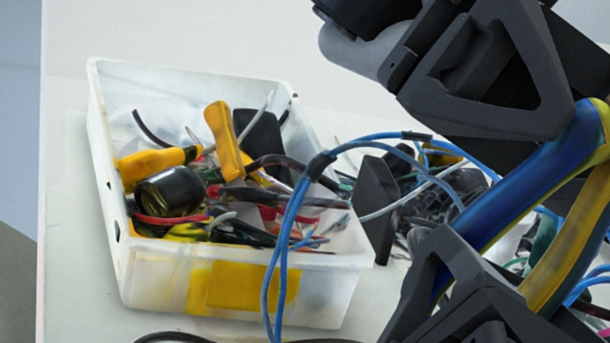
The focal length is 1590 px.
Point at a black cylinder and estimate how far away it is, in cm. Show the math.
Location: (162, 194)
Edges: (133, 192), (205, 192)
Apparent span = 205 - 133 = 72 px
True span ~ 4.7 cm
Depth = focal length * true span / apparent span = 1590 * 4.7 / 72 = 103.8 cm
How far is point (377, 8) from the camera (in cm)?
73.1
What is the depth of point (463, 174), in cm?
122.5
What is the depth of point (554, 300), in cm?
61.2
